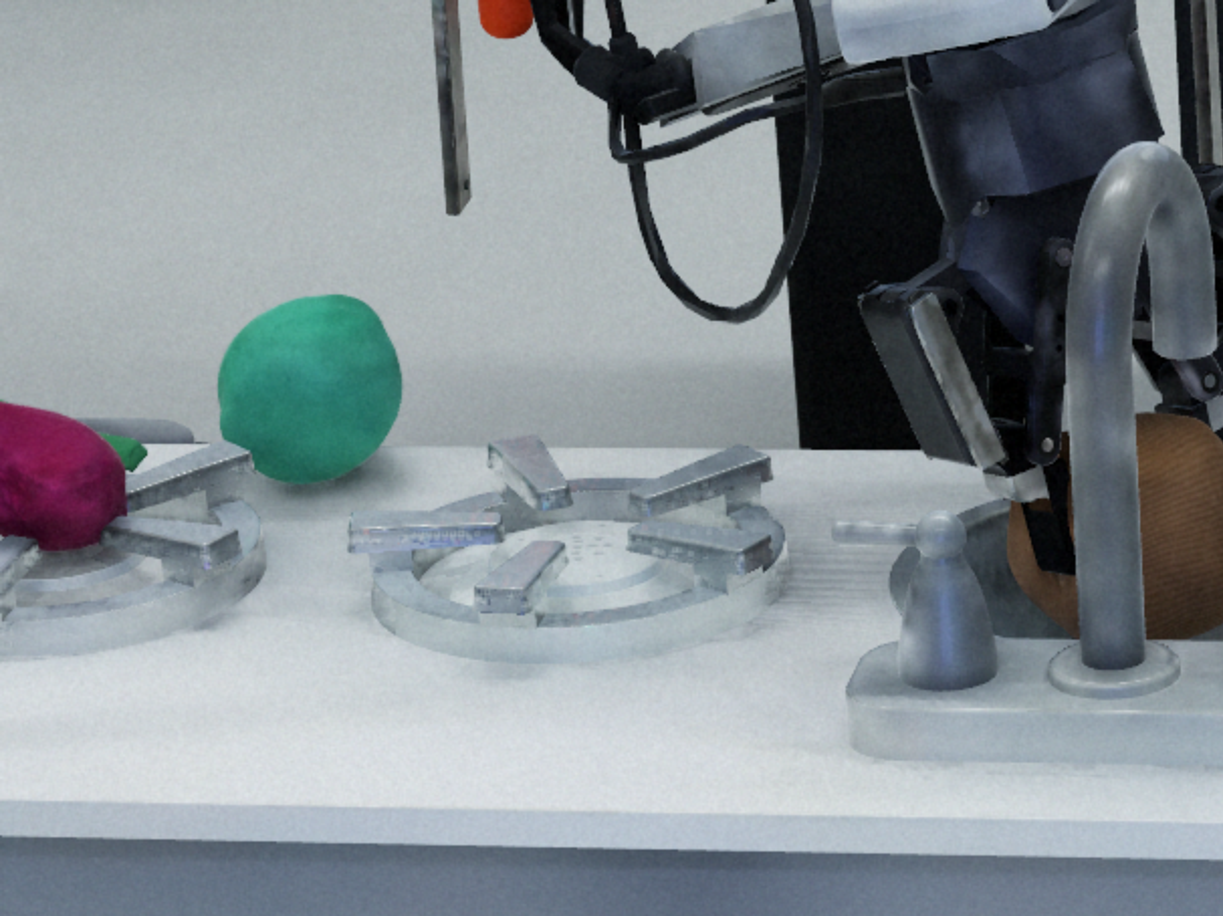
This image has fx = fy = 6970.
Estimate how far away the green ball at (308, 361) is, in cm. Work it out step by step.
True span ≈ 6.2 cm
Edge pixels: (305, 294), (316, 484)
Span in the image = sqrt((316 - 305)^2 + (484 - 294)^2) = 190 px
Distance from the camera = focal length * true span / span in the image = 6970 * 6.2 / 190 = 227.4 cm
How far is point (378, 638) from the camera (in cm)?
216.1
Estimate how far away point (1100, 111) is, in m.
2.11
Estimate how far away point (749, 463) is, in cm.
221.3
